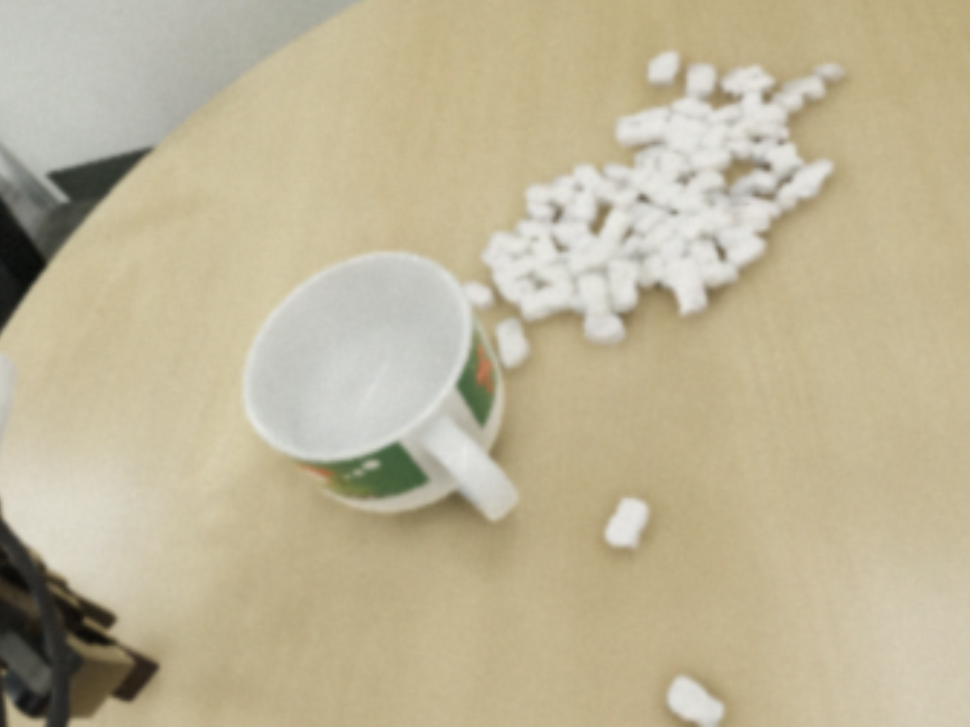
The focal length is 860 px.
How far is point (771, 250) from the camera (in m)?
0.484
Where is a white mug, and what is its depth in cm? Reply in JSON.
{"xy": [377, 377], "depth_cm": 50.1}
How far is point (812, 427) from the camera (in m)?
0.415
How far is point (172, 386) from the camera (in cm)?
56.9
